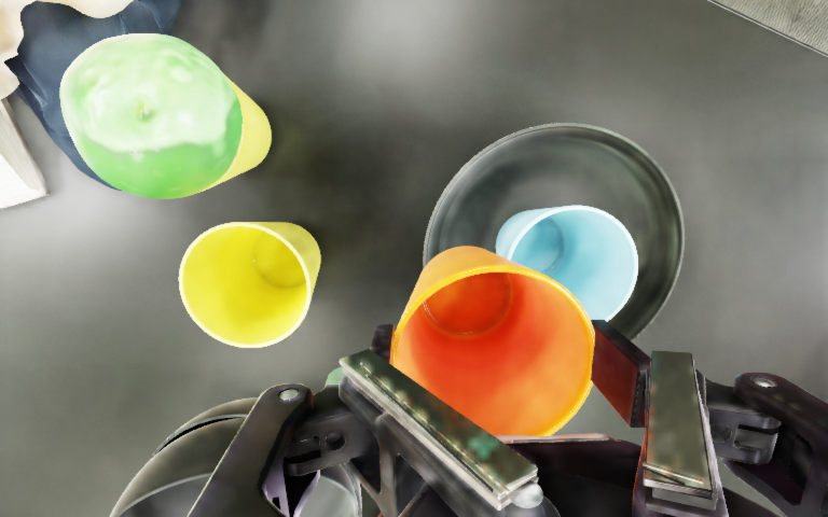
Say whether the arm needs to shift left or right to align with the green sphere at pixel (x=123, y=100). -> left
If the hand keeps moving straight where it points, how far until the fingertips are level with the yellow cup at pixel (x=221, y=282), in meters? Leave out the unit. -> 0.112
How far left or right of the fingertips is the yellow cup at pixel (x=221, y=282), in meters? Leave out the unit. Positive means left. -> 0.159
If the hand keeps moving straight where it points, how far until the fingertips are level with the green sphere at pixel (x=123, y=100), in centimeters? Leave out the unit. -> 3.4
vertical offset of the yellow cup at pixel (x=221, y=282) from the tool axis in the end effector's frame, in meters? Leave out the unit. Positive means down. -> 0.013
